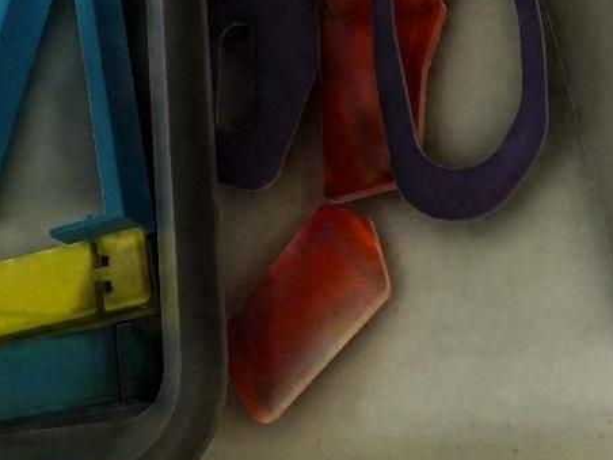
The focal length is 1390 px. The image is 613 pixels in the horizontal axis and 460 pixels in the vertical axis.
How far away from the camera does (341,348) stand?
242mm

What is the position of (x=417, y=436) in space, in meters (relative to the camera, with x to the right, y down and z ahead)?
(0.019, 0.035, 0.237)

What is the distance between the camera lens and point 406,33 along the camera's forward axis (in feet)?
0.81

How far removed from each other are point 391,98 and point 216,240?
4.7 cm

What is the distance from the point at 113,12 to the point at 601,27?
8.7 centimetres

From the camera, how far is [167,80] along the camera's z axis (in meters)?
0.21

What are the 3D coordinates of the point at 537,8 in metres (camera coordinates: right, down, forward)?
(0.038, -0.036, 0.232)

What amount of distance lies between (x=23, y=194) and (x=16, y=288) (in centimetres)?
2.4

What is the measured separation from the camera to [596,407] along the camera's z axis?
22.9cm

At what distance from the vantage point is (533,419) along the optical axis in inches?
9.13

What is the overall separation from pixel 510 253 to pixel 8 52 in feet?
0.33

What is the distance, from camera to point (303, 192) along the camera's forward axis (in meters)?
0.25

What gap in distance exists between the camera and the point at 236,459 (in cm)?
24.6

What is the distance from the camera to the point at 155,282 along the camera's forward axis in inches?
9.68
